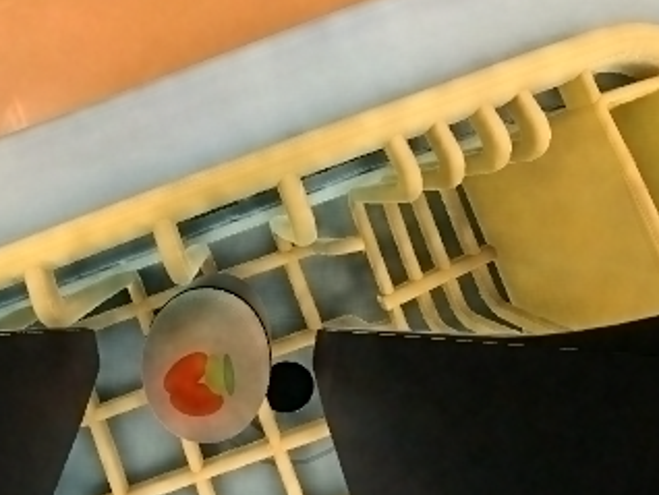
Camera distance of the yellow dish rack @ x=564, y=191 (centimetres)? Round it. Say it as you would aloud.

eleven centimetres

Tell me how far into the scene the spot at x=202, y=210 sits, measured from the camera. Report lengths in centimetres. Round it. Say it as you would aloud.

seven centimetres

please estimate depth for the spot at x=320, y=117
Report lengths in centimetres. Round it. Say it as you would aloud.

nine centimetres

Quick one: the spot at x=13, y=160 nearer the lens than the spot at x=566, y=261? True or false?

true

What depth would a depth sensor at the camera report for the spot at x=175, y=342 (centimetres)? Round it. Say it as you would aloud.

nine centimetres

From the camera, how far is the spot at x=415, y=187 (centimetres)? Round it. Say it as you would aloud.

eight centimetres

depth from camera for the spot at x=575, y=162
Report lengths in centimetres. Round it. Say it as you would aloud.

ten centimetres

